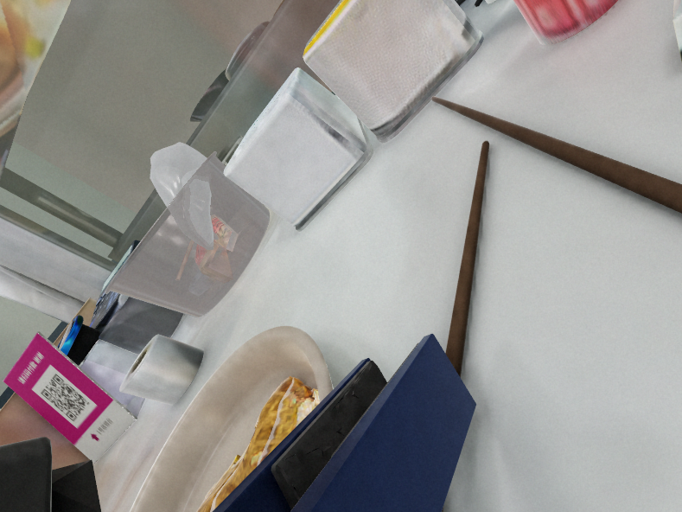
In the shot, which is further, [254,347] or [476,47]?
[476,47]

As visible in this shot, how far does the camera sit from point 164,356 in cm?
36.4

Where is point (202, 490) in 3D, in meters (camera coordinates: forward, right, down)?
(0.231, -0.086, 0.148)

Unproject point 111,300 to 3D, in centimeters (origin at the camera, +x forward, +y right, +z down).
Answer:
(55.2, -33.9, 6.6)

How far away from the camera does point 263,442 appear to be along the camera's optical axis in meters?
0.18

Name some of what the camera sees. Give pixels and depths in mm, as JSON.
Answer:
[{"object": "white box", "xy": [327, 133], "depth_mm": 320}, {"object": "purple qr code stand", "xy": [94, 422], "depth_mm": 477}]

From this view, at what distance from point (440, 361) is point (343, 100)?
266mm

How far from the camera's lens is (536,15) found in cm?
19.3

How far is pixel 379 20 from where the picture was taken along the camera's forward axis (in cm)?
26.8

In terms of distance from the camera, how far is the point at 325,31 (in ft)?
0.89

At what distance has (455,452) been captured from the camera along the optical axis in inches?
3.66

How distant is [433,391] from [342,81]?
267 mm

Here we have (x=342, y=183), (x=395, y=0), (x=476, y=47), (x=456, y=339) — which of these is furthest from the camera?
(x=342, y=183)

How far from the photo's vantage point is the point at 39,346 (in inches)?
17.97

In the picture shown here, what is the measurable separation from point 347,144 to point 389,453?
0.29m

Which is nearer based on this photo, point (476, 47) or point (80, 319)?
point (476, 47)

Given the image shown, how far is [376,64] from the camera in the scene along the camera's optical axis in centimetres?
28.4
